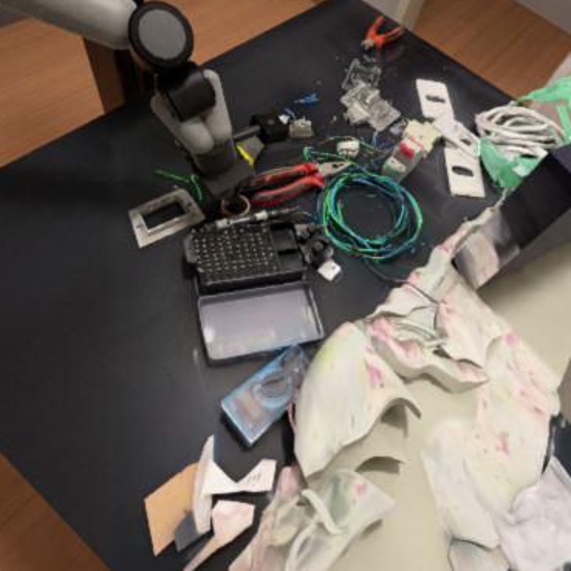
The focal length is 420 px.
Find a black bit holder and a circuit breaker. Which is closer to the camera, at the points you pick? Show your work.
Black bit holder: at (234, 254), depth ≈ 59.2 cm
Circuit breaker: at (403, 164), depth ≈ 75.2 cm
Compare the depths: 59.2 < 75.2
Closer: black bit holder
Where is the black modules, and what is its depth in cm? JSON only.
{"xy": [311, 249], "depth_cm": 64.4}
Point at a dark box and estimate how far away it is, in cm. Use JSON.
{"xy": [570, 181], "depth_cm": 48.7}
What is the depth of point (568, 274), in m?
0.758
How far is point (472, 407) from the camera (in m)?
0.589
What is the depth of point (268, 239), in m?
0.617
